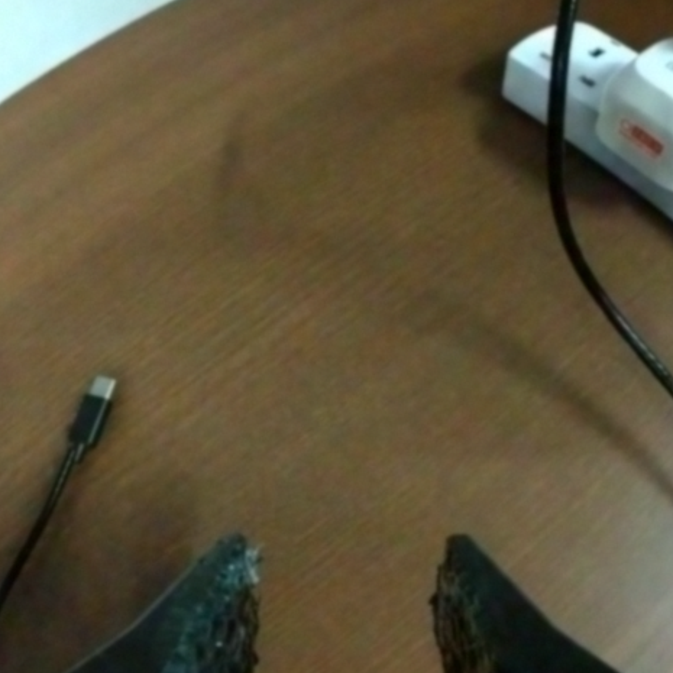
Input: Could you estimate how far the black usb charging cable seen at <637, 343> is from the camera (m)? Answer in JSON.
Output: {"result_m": 0.166}
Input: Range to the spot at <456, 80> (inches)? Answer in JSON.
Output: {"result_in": 10.9}
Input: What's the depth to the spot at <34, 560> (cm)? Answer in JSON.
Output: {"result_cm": 18.5}
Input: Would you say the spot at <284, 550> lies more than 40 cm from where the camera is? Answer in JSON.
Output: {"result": false}
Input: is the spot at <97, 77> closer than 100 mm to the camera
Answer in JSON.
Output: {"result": false}
